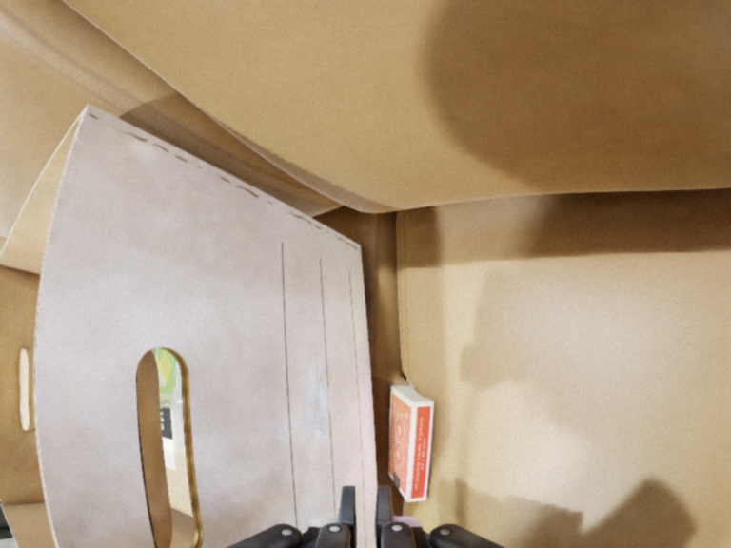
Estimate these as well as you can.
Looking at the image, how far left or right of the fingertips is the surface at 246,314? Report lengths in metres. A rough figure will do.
0.07 metres to the left.
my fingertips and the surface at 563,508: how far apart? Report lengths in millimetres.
Around 143 millimetres.
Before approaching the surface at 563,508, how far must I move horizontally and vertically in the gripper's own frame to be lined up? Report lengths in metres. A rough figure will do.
0.13 metres to the right and 0.04 metres down.
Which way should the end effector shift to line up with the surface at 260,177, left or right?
Left.
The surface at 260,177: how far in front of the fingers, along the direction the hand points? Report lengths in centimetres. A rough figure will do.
Around 6 centimetres.
